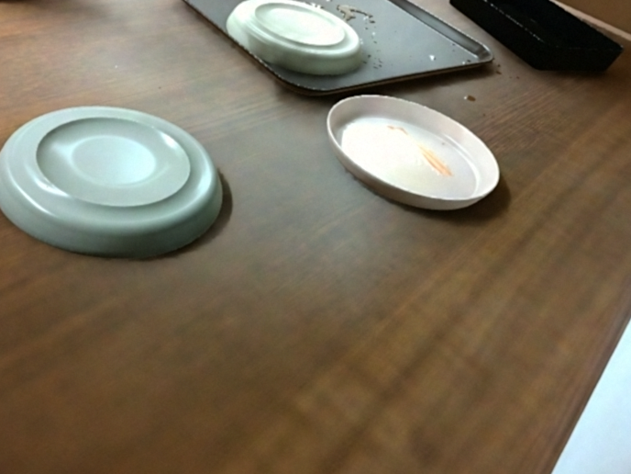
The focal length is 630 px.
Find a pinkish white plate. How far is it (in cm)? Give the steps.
Pixel: (408, 159)
Edges: (327, 120), (494, 187)
Size in pixels = sqrt((494 - 327)**2 + (187 - 120)**2) = 180 px
Physical size ~ 18.4 cm
Distance from the camera = focal length * physical size / size in pixels = 630 * 18.4 / 180 = 64.4 cm
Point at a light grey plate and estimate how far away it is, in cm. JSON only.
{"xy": [112, 180], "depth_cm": 48.7}
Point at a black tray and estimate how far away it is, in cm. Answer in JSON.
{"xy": [500, 12], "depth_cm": 100.6}
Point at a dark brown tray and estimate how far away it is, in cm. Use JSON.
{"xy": [381, 16], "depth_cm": 97.4}
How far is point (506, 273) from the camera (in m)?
0.56
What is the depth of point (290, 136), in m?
0.64
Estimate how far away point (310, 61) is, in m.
0.75
